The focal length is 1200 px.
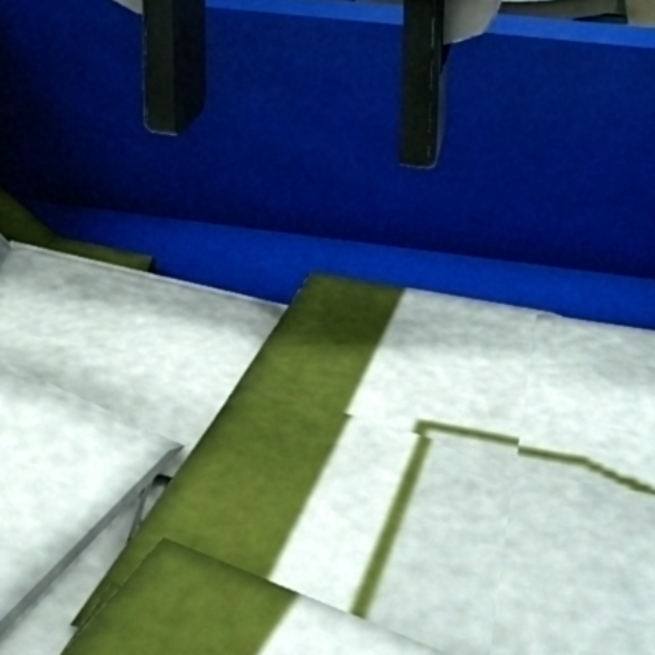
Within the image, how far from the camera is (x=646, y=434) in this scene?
0.262 meters

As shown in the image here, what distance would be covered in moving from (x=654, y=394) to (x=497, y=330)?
0.142 ft

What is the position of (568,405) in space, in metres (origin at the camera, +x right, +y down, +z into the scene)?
(0.054, 0.017, 0.271)

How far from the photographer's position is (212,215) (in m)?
0.371

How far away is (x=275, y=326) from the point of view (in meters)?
0.297

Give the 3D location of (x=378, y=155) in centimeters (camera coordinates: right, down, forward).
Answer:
(1.5, -5.1, 34.9)

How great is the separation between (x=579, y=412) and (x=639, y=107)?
0.102m

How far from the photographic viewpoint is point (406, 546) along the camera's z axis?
22.5 cm

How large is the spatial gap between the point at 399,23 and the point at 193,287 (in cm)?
9.4

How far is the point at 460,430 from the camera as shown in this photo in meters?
0.261

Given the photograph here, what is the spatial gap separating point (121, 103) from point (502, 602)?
0.208 m

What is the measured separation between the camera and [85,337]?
281mm

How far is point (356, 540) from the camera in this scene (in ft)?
0.736

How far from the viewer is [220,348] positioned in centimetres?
28.7

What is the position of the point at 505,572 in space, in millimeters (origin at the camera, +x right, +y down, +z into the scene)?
(33, 45, 221)

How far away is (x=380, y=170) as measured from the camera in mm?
351
